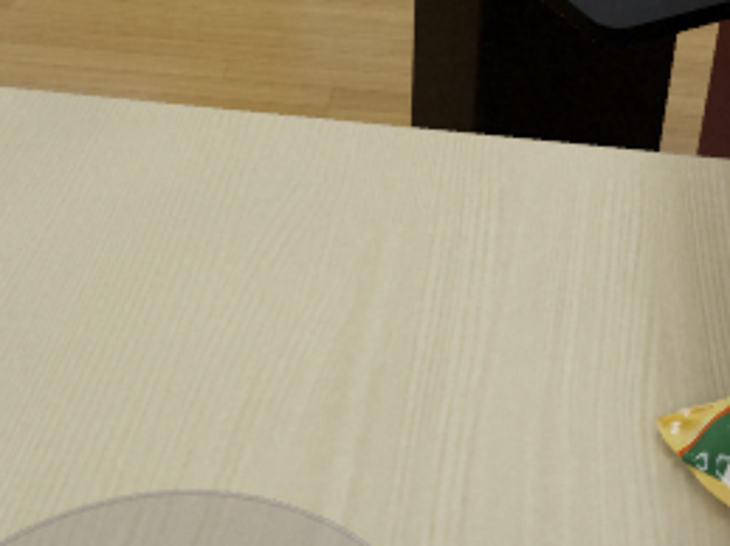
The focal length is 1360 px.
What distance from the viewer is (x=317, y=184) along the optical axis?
2.658 feet

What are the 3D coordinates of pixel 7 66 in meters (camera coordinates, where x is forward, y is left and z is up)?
(2.253, 0.585, 0.341)

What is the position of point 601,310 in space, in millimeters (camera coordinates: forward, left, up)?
(727, -127, -20)

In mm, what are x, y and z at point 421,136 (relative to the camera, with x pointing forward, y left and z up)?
(849, -35, 86)

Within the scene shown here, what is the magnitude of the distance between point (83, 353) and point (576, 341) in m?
0.250

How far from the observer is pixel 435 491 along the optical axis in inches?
24.94

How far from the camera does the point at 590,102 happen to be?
5.446 feet

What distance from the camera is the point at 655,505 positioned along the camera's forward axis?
0.627 meters

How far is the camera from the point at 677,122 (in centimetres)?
214.3

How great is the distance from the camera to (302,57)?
7.495 feet

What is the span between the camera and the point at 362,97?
219.2 centimetres

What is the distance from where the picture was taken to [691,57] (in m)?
2.300

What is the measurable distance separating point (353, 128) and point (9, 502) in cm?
33.2

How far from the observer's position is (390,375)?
689mm
